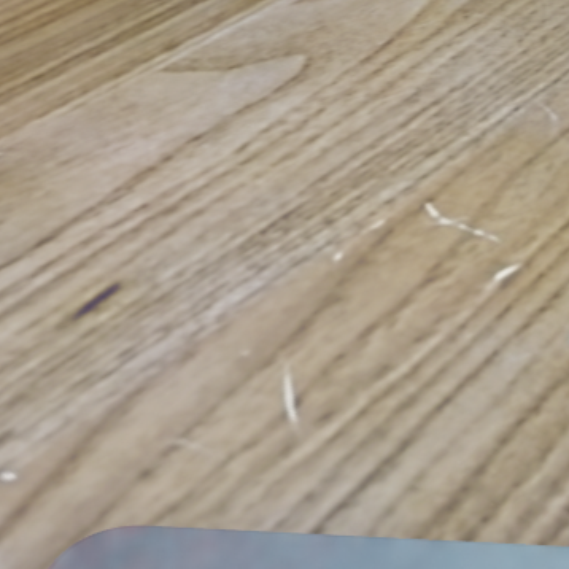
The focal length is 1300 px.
The camera is separated from pixel (210, 394) by 24.6cm.
The camera is separated from pixel (30, 209) by 29.0cm.
The camera is separated from pixel (429, 436) by 24.3cm.
The camera is separated from pixel (547, 266) by 28.9cm.
The camera is separated from pixel (142, 310) by 26.5cm.
